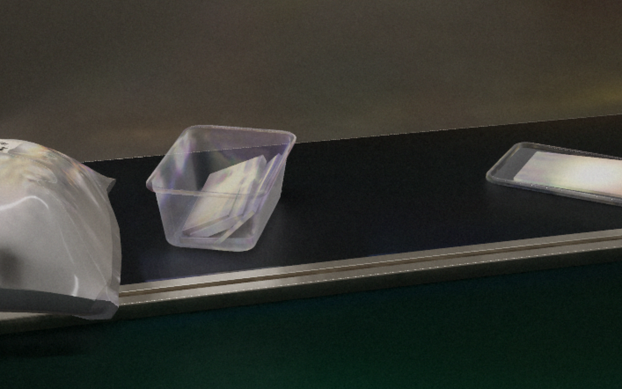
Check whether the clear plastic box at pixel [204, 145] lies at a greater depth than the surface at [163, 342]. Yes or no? Yes.
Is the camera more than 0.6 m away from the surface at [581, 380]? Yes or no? Yes.
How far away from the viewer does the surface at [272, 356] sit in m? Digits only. 1.33
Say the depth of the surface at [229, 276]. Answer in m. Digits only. 1.44
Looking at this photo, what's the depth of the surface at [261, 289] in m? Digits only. 1.42
